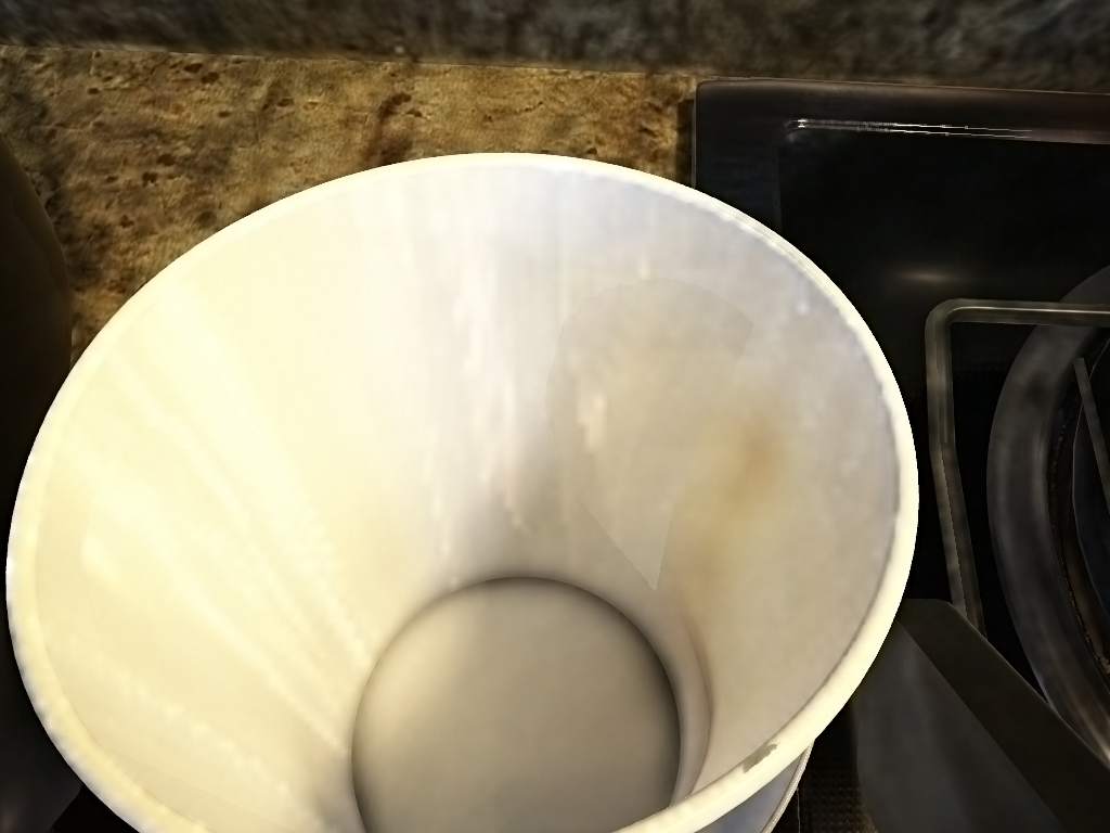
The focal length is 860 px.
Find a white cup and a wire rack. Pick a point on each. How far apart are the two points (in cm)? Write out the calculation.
White cup: pixel (227, 523), depth ≈ 11.9 cm
Wire rack: pixel (964, 565), depth ≈ 20.7 cm
Offset in the image plane ≈ 14.5 cm
Depth offset = 20.7 − 11.9 = 8.8 cm
Total distance = √(offset in the image plane² + depth offset²) = √(14.5² + 8.8²) = 17.0 cm
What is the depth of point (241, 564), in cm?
12.3
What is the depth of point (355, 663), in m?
0.167
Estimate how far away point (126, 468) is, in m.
0.097
